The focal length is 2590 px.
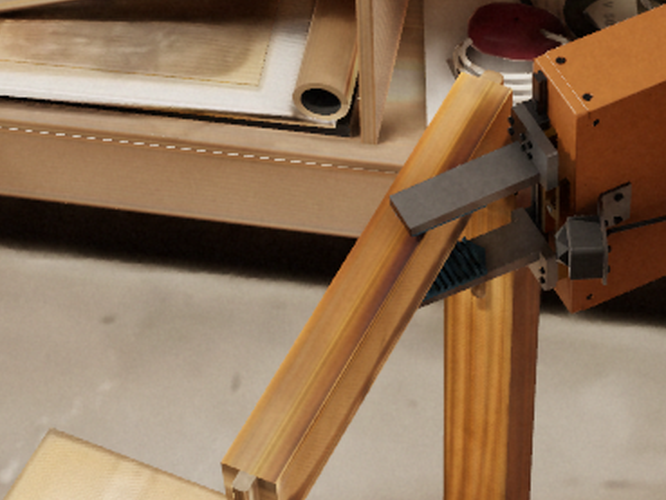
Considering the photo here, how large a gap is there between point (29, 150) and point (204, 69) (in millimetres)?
185

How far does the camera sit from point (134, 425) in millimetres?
2483

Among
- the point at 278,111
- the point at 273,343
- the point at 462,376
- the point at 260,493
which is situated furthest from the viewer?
the point at 273,343

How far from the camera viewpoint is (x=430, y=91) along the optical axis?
7.804 feet

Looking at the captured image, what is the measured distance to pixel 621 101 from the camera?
123.2 centimetres

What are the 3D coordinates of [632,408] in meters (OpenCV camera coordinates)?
(0.286, 0.152, 2.476)

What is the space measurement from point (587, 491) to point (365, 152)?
0.384 metres

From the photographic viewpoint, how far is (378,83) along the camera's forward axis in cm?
231.1

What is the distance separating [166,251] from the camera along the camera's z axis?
2614mm

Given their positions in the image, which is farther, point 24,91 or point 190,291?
point 190,291

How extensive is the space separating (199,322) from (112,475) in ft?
2.252

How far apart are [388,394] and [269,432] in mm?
1309

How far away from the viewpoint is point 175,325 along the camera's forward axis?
2555 mm

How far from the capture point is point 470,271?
1300 millimetres

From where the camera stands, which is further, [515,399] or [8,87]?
[8,87]

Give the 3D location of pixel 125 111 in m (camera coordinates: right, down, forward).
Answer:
(-0.191, -0.128, 2.384)

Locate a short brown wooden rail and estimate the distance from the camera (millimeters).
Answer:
(334, 381), 1205 millimeters

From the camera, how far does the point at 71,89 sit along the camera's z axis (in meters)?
2.370
